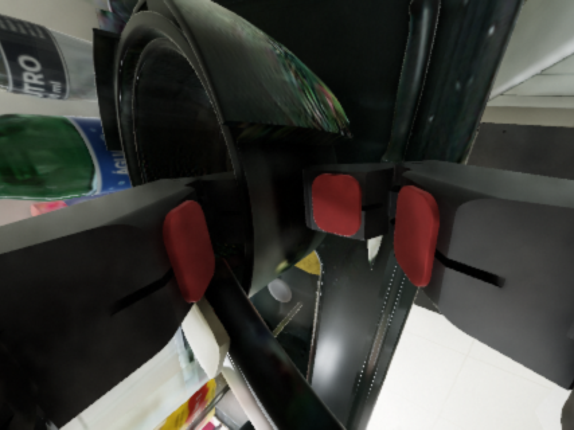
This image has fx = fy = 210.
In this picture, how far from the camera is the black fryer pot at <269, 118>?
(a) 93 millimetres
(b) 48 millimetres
(a) 93 millimetres
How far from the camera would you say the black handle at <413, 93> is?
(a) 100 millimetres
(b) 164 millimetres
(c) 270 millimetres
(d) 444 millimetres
(b) 164 millimetres
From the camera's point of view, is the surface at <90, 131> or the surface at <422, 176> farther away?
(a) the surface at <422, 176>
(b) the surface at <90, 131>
(b) the surface at <90, 131>
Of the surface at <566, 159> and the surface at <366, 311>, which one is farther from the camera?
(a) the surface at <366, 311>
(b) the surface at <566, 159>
(b) the surface at <566, 159>
